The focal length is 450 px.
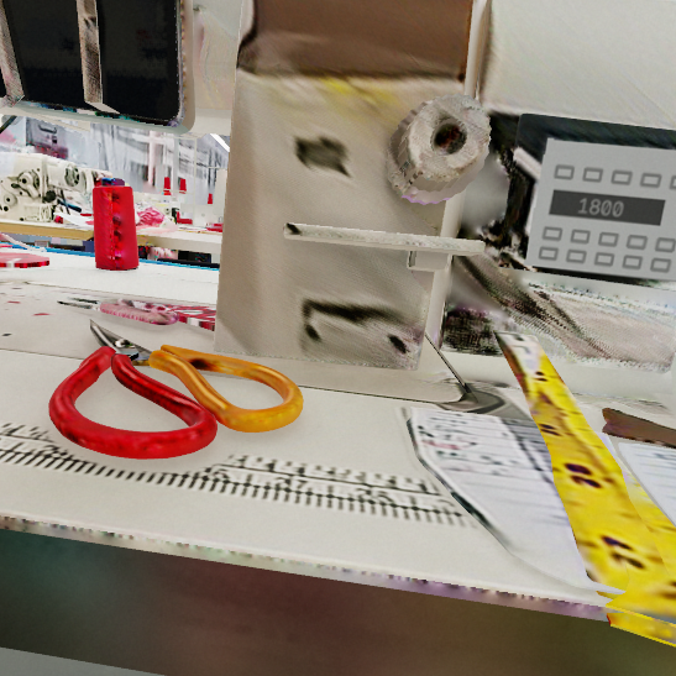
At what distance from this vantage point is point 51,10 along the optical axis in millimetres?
214

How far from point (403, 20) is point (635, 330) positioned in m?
0.200

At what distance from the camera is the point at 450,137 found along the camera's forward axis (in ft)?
0.695

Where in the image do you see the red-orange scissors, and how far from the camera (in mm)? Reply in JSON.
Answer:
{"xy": [203, 430], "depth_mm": 147}

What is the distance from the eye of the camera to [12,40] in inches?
8.64

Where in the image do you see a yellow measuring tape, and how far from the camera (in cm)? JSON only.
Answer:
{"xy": [658, 586], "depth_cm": 11.4}

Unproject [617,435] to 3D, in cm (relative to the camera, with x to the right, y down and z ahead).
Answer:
(12.2, 4.3, 21.0)

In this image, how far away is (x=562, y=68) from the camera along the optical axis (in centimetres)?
22.8

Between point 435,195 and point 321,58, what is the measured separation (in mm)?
91

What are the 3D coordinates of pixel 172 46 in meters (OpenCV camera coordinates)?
(-0.086, -0.150, 0.222)

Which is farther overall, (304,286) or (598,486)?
(304,286)

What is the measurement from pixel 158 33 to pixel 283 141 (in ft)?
0.266

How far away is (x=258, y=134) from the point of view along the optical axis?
0.236 m

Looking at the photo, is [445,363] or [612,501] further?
[445,363]

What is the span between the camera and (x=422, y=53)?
226 mm

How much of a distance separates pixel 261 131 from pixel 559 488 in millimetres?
211

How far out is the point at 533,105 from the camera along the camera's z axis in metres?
0.230

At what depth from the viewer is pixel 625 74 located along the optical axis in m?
0.230

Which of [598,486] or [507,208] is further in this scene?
[507,208]
